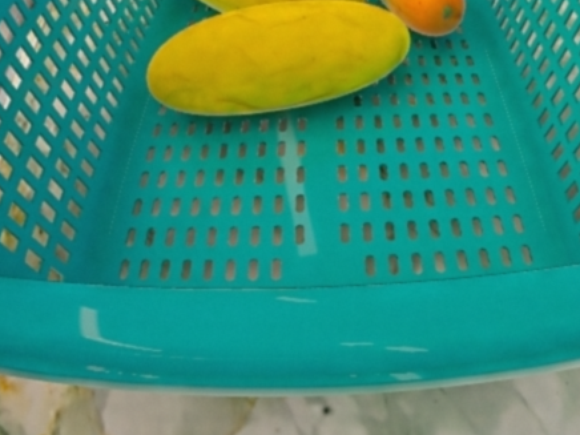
[request] Estimate the real-world distance between the teal plastic basket located at <403, 322> and the spot at pixel <361, 238>. [inches] Leave out the unit.
[reply] 5.1
[request] What's the as-the-crow-flies distance from the spot at pixel <417, 141> to the elongated yellow fruit located at <217, 80>? [inches] Leave out the unit.
[reply] 3.8
[request] how far away is the spot at pixel <496, 57> from the spot at pixel <144, 31>
[inches] Leave out the unit.
[reply] 7.8
[request] what's the real distance the spot at pixel <363, 19> to the spot at pixel <100, 370>
[inches] Leave out the unit.
[reply] 7.4
